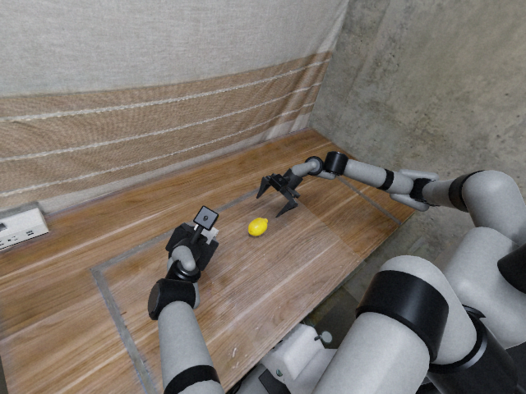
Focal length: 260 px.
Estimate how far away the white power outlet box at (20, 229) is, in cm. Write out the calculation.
Physical size ≈ 8.3 cm
Opposite edges: (15, 214), (24, 241)
Apparent size = √((24 − 15)² + (241 − 214)²) = 28 px
Distance from the camera = focal length × physical size / apparent size = 260 × 8.3 / 28 = 77.1 cm
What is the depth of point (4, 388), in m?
1.159
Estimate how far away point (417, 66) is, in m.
1.055
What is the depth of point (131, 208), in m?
0.904
